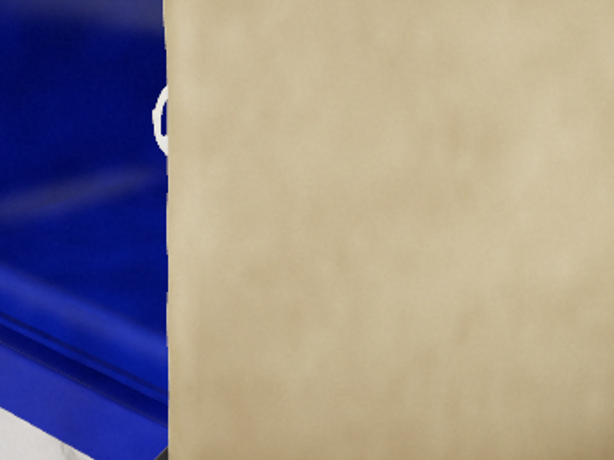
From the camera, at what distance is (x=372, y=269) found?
7.3 cm

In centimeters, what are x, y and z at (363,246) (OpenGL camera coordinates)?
(0.3, -0.1, -7.3)

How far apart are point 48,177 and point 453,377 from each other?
26.3cm

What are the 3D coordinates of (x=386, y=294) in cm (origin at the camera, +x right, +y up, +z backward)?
(0.4, -0.4, -7.4)

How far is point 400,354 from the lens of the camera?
0.075 m

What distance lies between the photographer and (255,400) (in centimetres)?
7.5

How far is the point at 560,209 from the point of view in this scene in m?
0.073

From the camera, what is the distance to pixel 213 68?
69 mm

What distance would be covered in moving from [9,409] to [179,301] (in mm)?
221

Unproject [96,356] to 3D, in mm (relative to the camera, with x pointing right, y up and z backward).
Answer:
(-44, -27, -277)

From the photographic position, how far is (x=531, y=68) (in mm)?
70

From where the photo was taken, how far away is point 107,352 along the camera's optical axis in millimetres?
274

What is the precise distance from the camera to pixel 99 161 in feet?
1.108

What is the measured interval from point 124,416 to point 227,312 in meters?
0.190

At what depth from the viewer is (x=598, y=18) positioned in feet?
0.229

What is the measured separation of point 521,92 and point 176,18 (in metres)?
0.019
